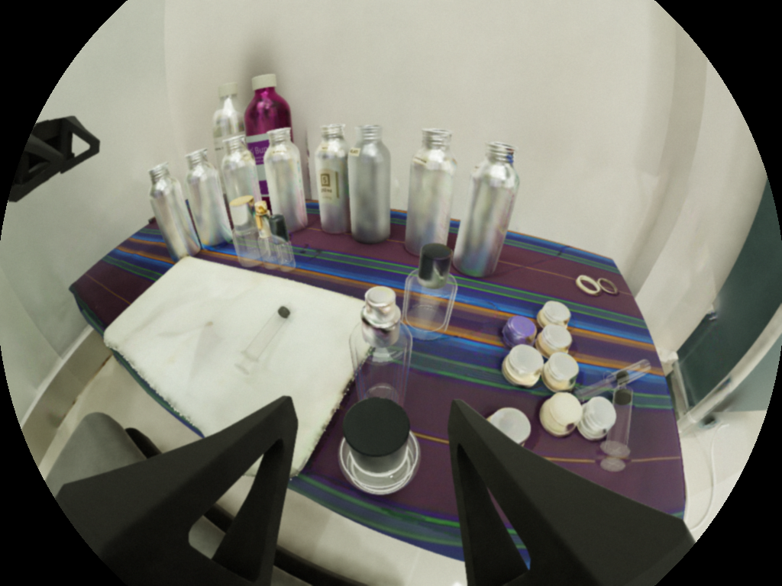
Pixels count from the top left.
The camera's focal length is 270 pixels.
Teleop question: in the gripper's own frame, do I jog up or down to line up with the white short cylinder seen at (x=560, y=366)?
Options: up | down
down

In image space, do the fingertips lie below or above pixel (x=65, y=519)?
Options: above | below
above

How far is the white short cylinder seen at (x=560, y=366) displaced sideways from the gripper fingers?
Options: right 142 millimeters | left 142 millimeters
right 142 millimeters

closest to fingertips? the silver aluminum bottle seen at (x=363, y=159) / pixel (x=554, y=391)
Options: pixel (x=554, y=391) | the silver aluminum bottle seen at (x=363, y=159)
pixel (x=554, y=391)

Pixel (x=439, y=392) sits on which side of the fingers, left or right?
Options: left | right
right

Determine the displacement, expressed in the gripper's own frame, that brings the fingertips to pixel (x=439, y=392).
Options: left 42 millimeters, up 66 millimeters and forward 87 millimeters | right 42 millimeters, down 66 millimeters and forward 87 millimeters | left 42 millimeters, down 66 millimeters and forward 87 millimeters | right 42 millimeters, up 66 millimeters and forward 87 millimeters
right 42 millimeters, down 66 millimeters and forward 87 millimeters

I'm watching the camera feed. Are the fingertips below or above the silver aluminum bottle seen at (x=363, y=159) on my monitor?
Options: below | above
below

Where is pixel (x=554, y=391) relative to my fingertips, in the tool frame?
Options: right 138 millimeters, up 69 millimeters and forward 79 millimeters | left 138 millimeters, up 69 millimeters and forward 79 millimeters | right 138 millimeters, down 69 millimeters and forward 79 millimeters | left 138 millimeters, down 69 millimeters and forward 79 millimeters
right 138 millimeters, down 69 millimeters and forward 79 millimeters

